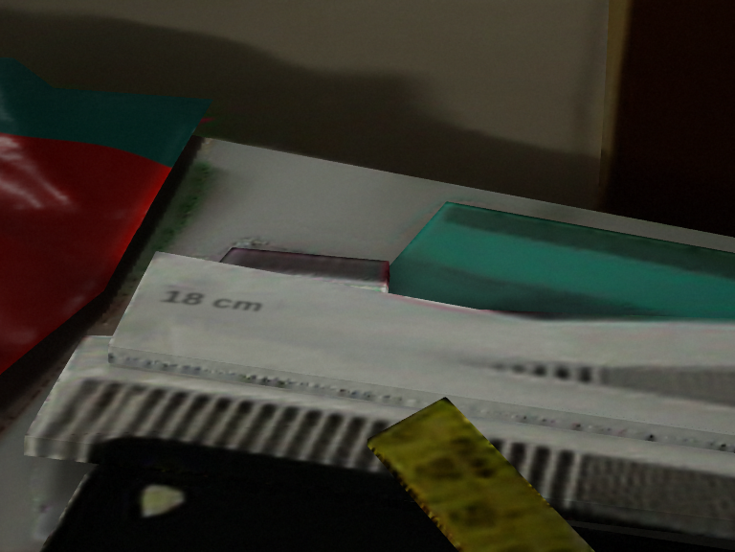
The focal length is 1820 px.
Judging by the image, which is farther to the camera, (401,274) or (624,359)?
(401,274)

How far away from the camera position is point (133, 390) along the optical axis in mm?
330

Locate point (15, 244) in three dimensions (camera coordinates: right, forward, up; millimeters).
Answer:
(-73, 377, 6)

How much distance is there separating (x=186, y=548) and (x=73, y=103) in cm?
17.4

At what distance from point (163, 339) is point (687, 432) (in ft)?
0.322

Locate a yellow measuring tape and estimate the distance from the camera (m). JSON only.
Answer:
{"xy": [434, 458], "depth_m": 0.272}

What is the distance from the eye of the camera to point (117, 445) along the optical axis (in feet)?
1.006

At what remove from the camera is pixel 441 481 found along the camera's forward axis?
0.266 m

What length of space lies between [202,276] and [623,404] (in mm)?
89

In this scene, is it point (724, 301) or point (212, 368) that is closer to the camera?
point (212, 368)

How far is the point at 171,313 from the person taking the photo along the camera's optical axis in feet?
1.148

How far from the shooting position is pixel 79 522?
11.65 inches

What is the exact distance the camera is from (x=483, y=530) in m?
0.256

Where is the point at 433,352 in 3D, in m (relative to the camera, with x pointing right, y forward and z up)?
(0.012, 0.343, -0.014)

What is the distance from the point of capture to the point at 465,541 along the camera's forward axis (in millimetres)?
253

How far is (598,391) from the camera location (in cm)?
33.5

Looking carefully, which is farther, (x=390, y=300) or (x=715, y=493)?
(x=390, y=300)

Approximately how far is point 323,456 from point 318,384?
2.8 cm
